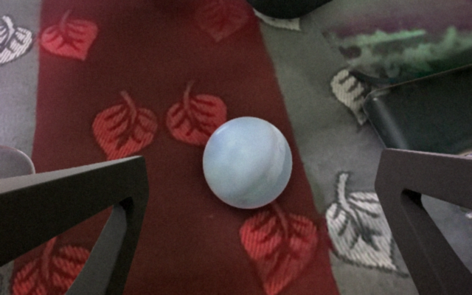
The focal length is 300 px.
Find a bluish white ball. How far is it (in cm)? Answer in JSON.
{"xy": [246, 166], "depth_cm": 17.3}
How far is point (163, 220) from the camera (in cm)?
19.9
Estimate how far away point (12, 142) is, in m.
0.22
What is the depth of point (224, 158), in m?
0.18
